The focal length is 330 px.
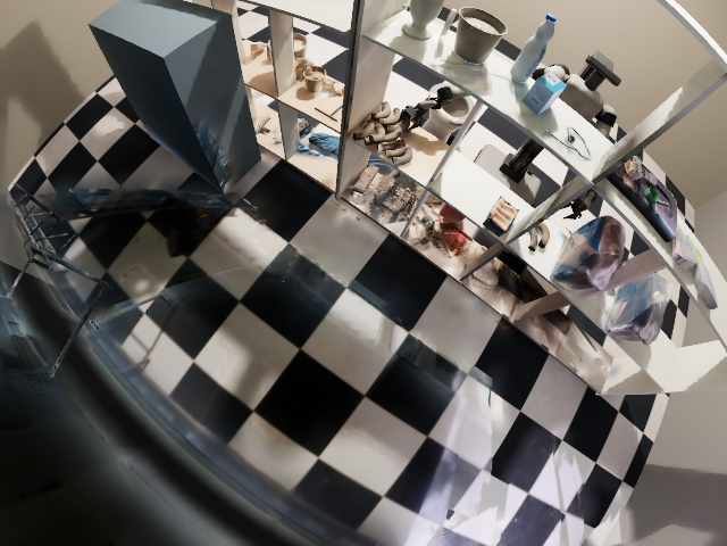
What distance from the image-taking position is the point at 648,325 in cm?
103.9

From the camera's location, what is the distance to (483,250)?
189.9 centimetres

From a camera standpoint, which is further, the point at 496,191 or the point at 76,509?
the point at 496,191

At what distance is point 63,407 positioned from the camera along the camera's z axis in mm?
824

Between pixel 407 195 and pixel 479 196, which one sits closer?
pixel 479 196

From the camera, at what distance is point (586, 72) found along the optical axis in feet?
3.537

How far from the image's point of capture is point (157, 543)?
2.109 ft

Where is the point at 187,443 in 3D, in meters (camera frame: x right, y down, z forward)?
(-0.944, 0.914, 1.456)

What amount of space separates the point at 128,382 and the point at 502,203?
7.061 feet

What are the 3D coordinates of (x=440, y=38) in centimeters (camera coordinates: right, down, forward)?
(25.5, -78.2, 89.7)

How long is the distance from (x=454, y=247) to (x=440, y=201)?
0.318 meters

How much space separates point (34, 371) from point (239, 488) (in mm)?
1140

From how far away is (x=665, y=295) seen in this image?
1037mm

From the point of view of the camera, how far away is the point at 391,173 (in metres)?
2.019

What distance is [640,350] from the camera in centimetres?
128.5

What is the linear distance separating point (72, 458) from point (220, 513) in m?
0.674

